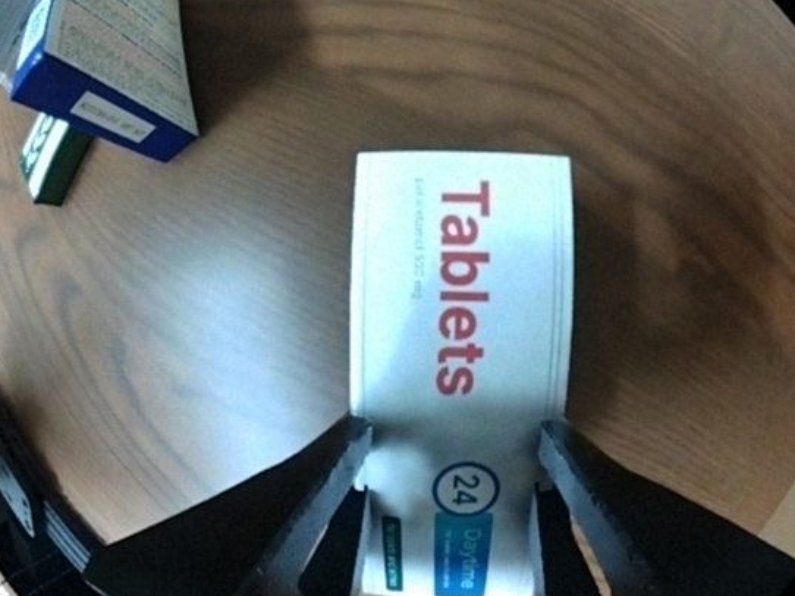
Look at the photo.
The forward offset of the box at column 122, row 43 from the gripper's fingertips along the approach axis is 4.8 cm.
To line up with the box at column 122, row 43, the gripper must shift left.
Measured in the wrist cam image, the box at column 122, row 43's vertical distance from the end effector's aim line is 13.0 cm up.
